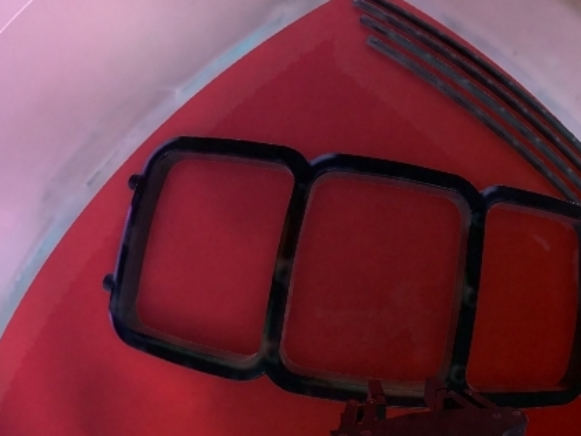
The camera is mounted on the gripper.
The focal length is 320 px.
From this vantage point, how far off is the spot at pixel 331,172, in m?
0.244m
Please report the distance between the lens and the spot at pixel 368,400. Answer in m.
0.146m
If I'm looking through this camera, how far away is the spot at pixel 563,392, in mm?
167mm
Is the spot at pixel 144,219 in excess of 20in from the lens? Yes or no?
no
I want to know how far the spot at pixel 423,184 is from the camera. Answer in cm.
22.8cm
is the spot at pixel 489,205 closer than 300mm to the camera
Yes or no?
yes
